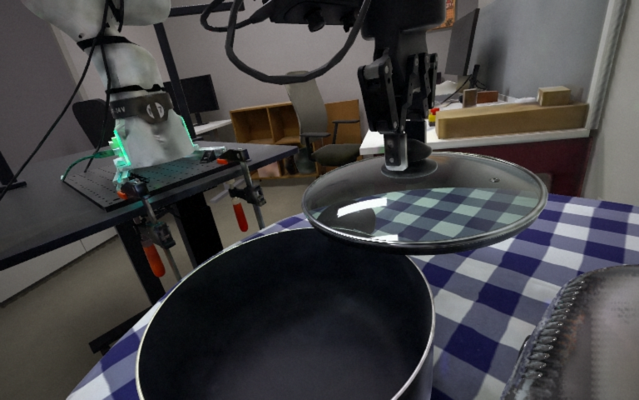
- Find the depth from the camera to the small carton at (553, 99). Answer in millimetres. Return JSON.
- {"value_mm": 1003}
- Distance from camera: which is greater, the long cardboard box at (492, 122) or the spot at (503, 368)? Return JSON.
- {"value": "long cardboard box at (492, 122)"}
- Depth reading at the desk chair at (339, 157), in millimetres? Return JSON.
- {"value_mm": 2260}
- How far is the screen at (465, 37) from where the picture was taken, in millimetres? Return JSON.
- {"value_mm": 1755}
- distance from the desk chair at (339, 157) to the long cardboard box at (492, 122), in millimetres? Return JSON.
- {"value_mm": 1303}
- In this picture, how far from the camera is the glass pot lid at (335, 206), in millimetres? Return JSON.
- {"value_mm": 287}
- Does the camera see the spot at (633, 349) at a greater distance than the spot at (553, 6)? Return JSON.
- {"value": false}
